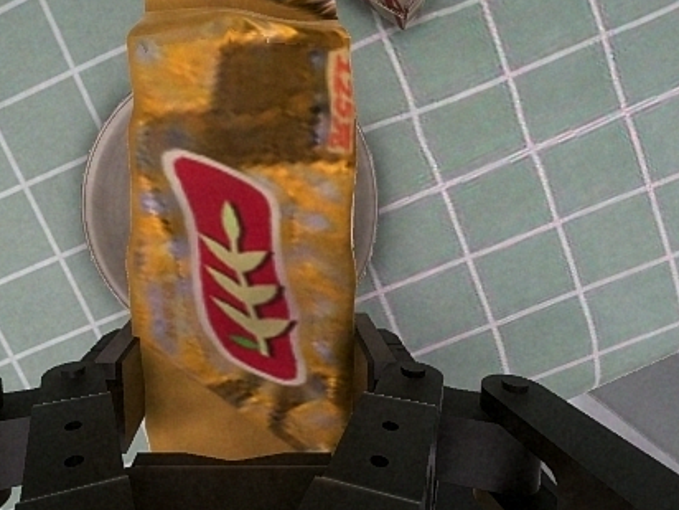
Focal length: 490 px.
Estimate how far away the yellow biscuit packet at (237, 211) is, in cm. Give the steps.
Physical size: about 5.5 cm
Opposite edges: (130, 211), (352, 211)
Size in pixels = 352 - 130 = 222 px
Distance from the camera = focal length * physical size / size in pixels = 490 * 5.5 / 222 = 12.1 cm
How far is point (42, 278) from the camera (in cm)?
24.9
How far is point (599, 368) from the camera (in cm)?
26.1
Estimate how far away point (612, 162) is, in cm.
24.1
